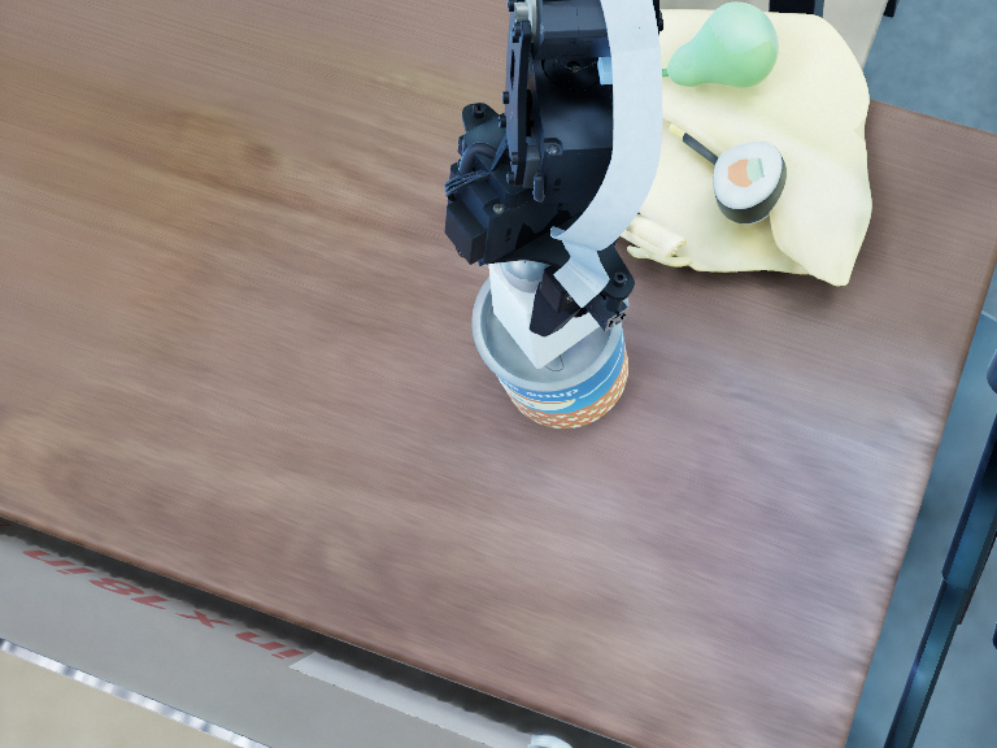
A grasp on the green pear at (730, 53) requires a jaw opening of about 4.6 centimetres.
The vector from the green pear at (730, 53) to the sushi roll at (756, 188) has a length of 6.8 centimetres.
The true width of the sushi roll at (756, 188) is 3.5 centimetres.
